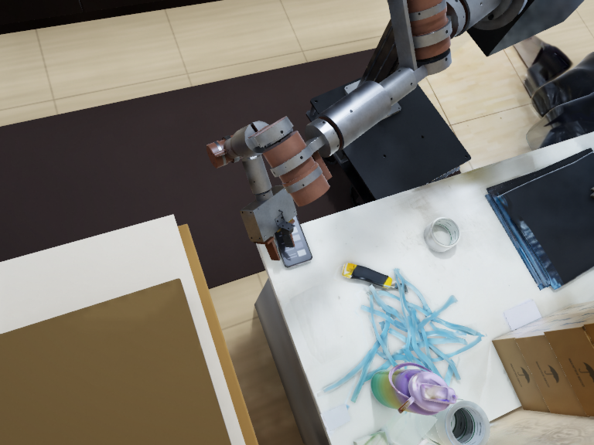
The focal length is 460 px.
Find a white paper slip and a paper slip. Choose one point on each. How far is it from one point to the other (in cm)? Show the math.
White paper slip: at (530, 308), depth ≈ 130.5 cm
Paper slip: at (339, 419), depth ≈ 111.9 cm
Offset across the image ≈ 60.7 cm
Depth offset = 130.5 − 111.9 = 18.6 cm
Distance = √(offset across the image² + depth offset²) = √(60.7² + 18.6²) = 63.5 cm
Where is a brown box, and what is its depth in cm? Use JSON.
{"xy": [547, 362], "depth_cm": 105.9}
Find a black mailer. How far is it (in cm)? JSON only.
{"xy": [525, 247], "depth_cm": 136.4}
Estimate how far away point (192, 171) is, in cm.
202.2
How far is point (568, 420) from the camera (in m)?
1.02
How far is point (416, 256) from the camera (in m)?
1.30
